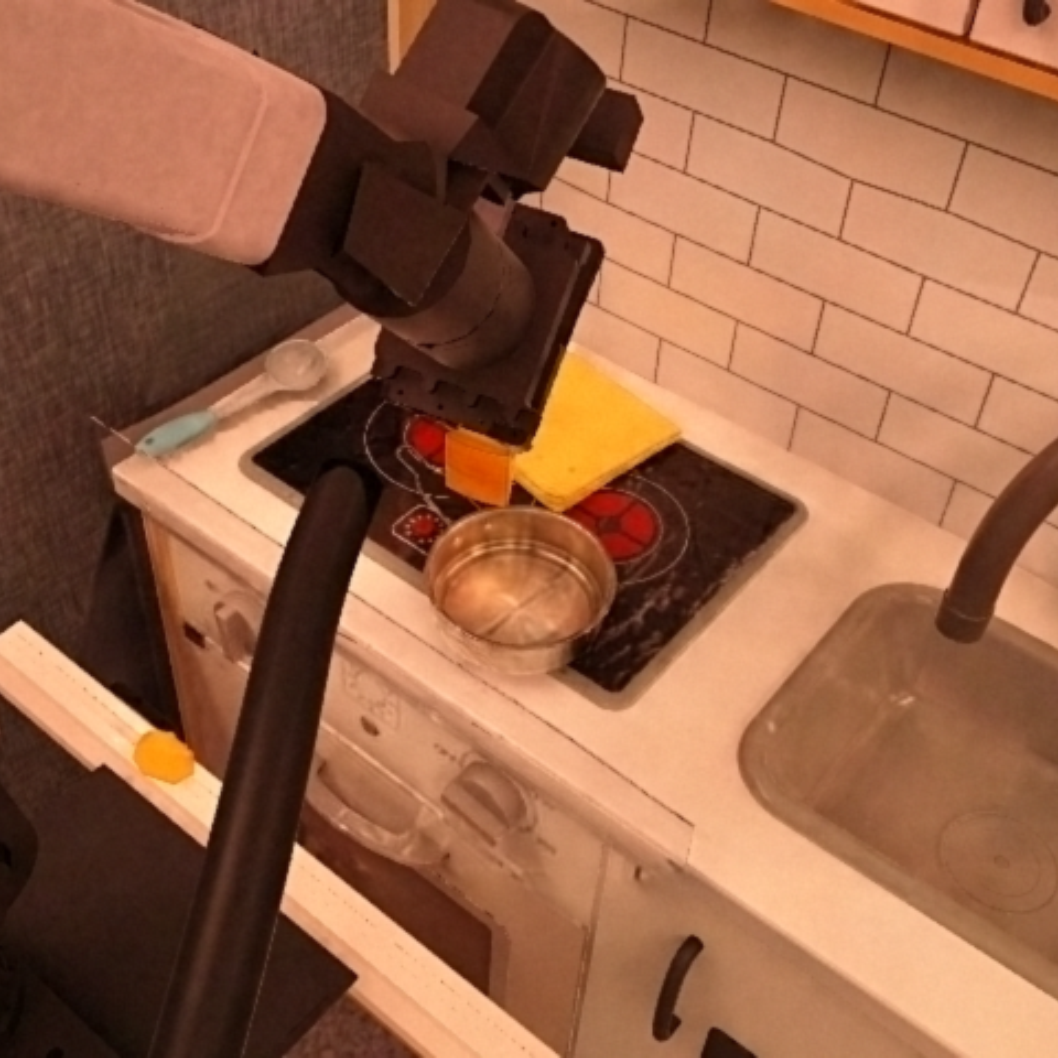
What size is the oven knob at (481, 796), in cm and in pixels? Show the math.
True span: about 4.0 cm
Endpoints: (456, 774), (515, 826)
Span in pixels = sqrt((515 - 456)^2 + (826 - 774)^2) = 79 px
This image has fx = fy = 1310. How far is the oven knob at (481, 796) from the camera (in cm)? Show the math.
Depth = focal length * true span / span in pixels = 1310 * 4.0 / 79 = 66.3 cm
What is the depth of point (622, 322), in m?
0.825
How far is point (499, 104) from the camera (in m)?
0.460
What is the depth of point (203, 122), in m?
0.354
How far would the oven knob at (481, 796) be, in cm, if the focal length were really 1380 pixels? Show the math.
Depth = focal length * true span / span in pixels = 1380 * 4.0 / 79 = 69.9 cm
